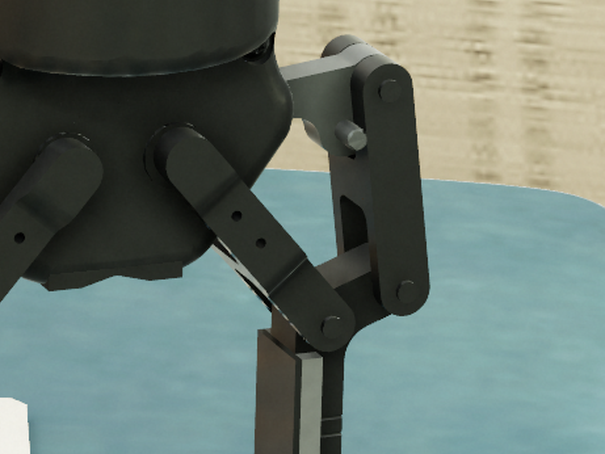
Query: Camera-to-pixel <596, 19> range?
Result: Roughly 7.5 ft from the viewpoint.
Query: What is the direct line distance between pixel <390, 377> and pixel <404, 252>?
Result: Just about 2.5 ft.
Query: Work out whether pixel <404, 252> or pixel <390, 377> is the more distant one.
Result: pixel <390, 377>
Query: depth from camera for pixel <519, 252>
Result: Around 6.7 ft.
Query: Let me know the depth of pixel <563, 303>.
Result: That's 6.5 ft.
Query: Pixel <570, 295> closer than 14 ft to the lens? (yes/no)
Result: Yes.
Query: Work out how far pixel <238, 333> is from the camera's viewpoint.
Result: About 6.3 ft.
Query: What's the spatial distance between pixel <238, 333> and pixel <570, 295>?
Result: The distance is about 0.5 ft.
